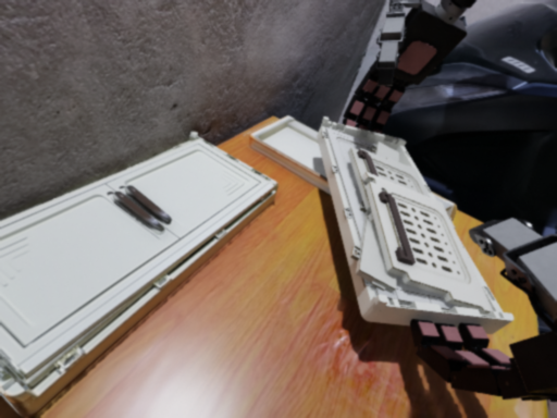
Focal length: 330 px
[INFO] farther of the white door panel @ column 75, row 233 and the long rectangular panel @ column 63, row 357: white door panel
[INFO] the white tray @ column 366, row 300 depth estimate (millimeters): 431
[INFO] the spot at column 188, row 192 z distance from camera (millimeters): 547
